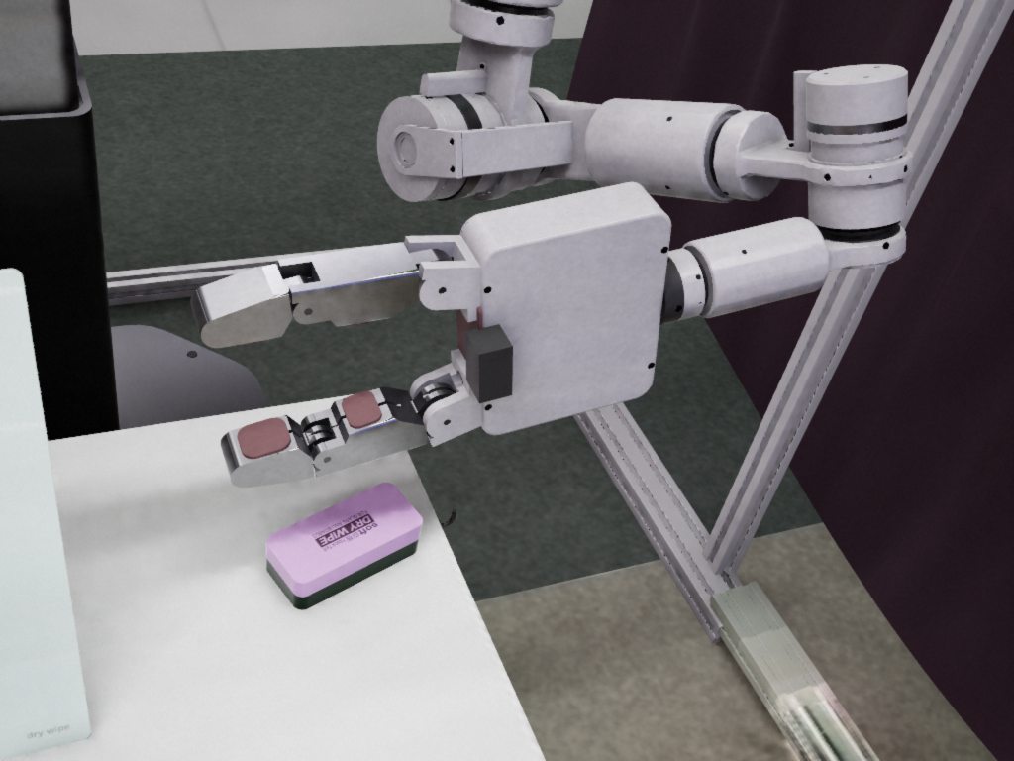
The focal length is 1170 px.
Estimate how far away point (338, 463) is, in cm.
75.3
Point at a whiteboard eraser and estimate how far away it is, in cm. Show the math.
Location: (295, 566)
Edges: (273, 579), (414, 509)
Apparent size = √((414 − 273)² + (579 − 509)²) = 157 px
Actual size ≈ 11.2 cm
Distance from the camera = focal length × actual size / apparent size = 1170 × 11.2 / 157 = 83.5 cm
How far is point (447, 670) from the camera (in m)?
0.798
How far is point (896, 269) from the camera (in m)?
1.633
